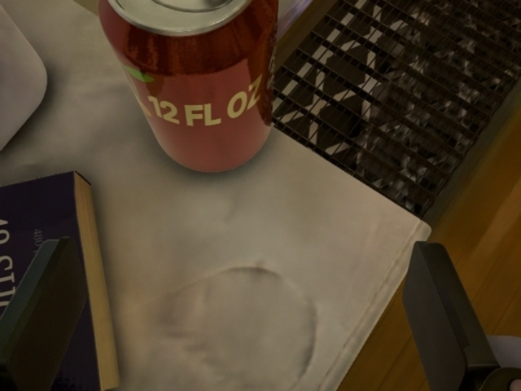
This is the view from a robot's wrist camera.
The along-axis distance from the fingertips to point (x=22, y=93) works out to 13.2 cm.
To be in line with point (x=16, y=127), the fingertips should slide 12.7 cm left.
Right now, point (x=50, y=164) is 17.5 cm from the gripper tips.
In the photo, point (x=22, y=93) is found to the left of the gripper.
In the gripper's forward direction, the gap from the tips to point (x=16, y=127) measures 13.1 cm.
